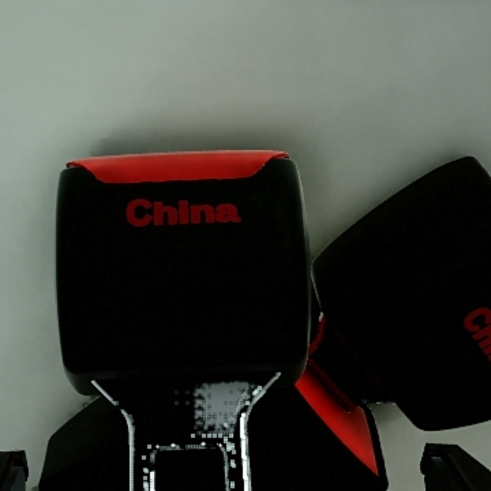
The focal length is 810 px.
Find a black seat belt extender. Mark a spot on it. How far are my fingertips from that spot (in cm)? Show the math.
Where the fingertips would meet: pixel (232, 454), depth: about 12.2 cm
Black seat belt extender: pixel (135, 285), depth: about 14.6 cm
Ahead = object depth - fingertip depth = 14.6 - 12.2 = 2.4 cm
Right of the fingertips: about -1.7 cm
Down from the fingertips: about -2.4 cm
Total distance = sqrt(ahead^2 + right^2 + down^2) = sqrt(2.4^2 + (-1.7)^2 + (-2.4)^2) = 3.8 cm
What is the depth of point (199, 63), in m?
0.17
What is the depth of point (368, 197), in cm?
18.4
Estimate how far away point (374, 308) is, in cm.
16.6
